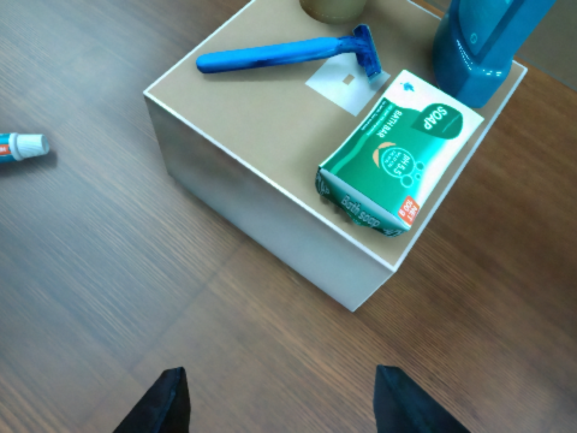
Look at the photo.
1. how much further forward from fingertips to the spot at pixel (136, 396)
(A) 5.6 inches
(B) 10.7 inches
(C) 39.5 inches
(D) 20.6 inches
(A)
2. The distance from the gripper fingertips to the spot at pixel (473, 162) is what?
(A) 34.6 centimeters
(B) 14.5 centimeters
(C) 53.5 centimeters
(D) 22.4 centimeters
(A)
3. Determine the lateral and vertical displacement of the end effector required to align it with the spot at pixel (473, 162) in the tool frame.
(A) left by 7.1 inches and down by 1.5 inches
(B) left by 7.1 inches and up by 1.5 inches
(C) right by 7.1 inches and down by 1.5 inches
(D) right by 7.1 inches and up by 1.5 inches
(C)
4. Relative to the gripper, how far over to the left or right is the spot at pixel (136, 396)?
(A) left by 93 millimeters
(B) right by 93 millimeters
(A)
